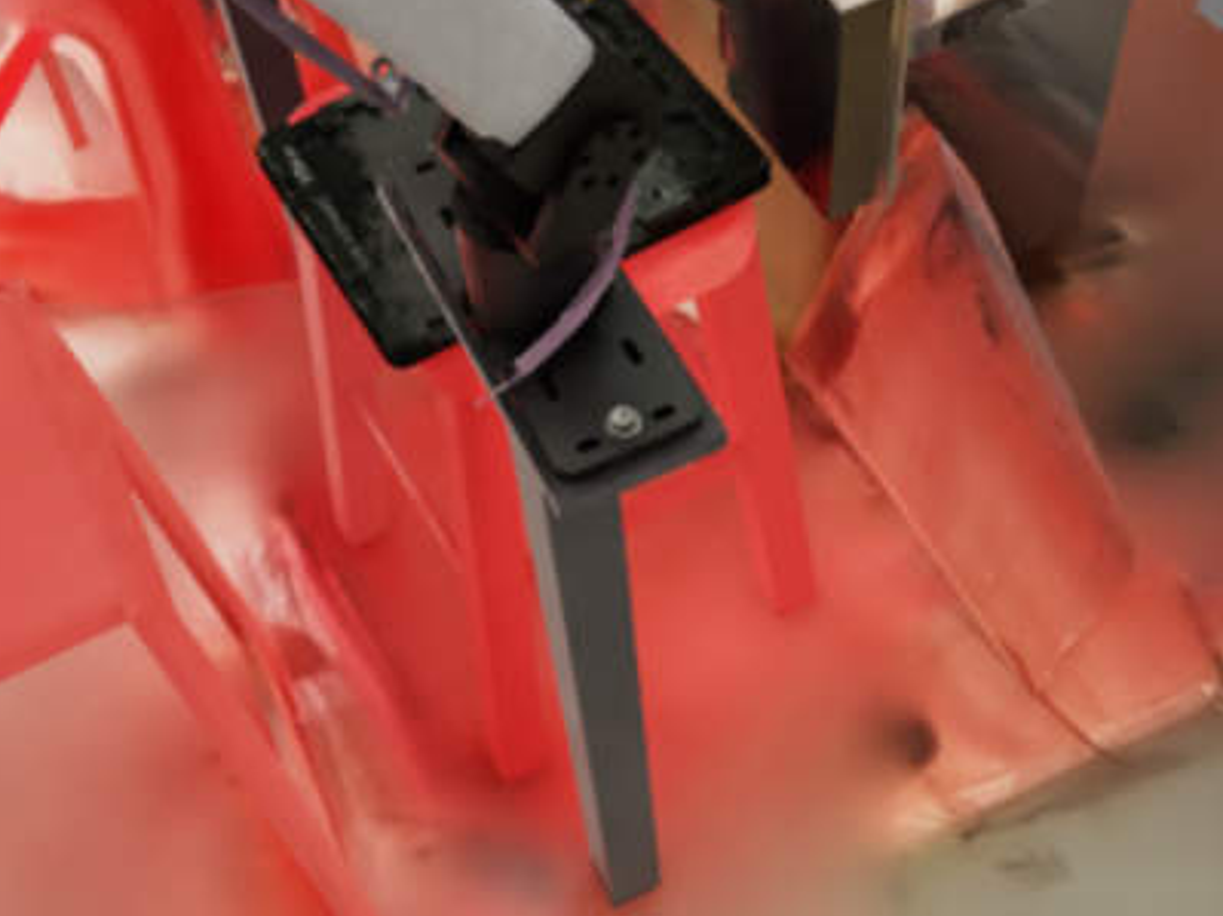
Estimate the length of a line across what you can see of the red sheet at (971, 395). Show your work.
True span: about 37.5 cm
Endpoints: (849, 229), (1118, 593)
Span in pixels = sqrt((1118 - 849)^2 + (593 - 229)^2) = 453 px
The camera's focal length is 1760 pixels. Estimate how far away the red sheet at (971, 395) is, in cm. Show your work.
Distance = focal length * true span / span in pixels = 1760 * 37.5 / 453 = 145.7 cm
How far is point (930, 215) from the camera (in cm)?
136.6
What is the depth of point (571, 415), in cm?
74.8
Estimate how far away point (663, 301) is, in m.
1.119
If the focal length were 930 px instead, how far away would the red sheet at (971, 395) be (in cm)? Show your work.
Distance = focal length * true span / span in pixels = 930 * 37.5 / 453 = 77.0 cm
